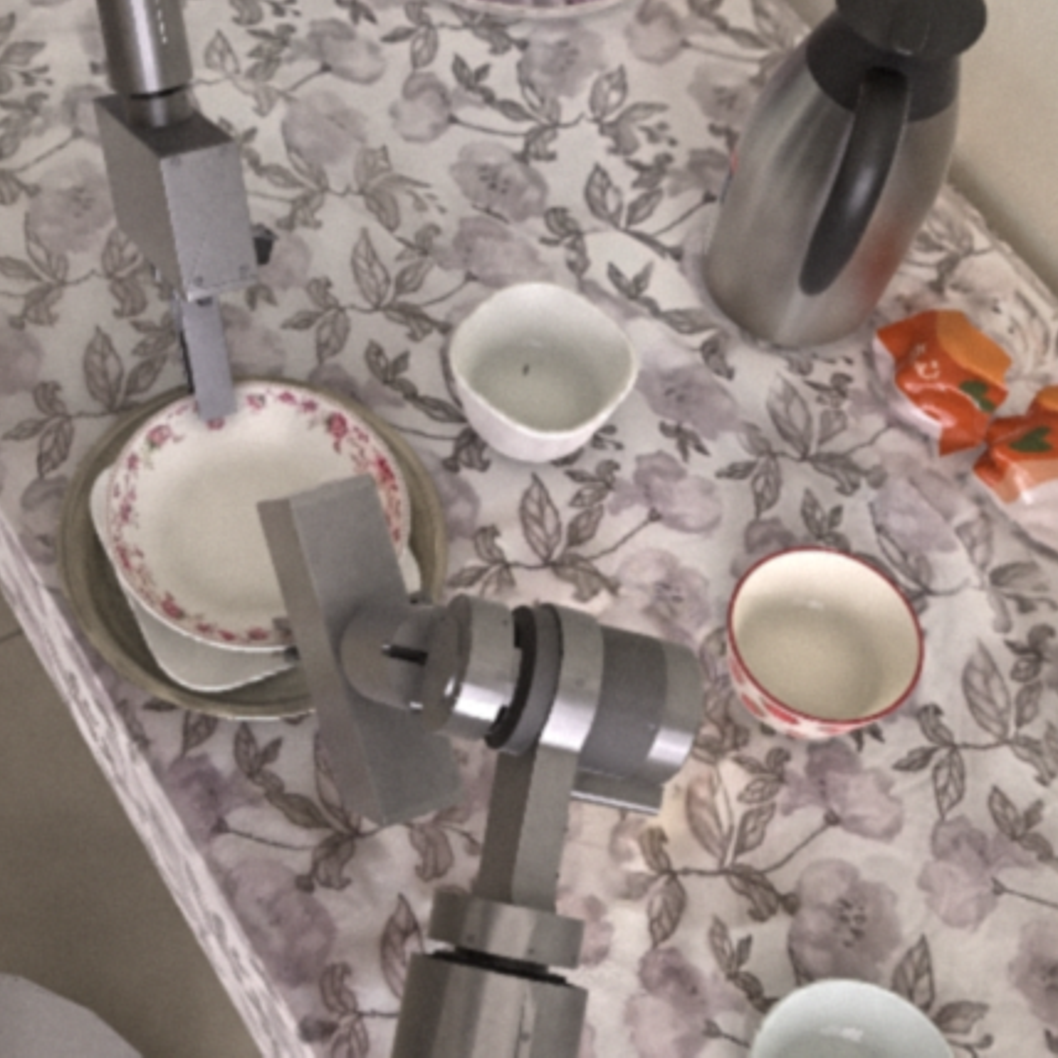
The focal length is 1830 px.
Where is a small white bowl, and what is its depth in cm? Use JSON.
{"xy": [525, 367], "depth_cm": 121.6}
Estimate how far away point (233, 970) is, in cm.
109.5
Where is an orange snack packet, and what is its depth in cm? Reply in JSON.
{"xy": [1027, 463], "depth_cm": 117.1}
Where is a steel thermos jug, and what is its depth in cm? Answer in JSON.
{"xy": [814, 268], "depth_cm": 108.9}
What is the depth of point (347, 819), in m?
1.054
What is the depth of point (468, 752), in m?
1.080
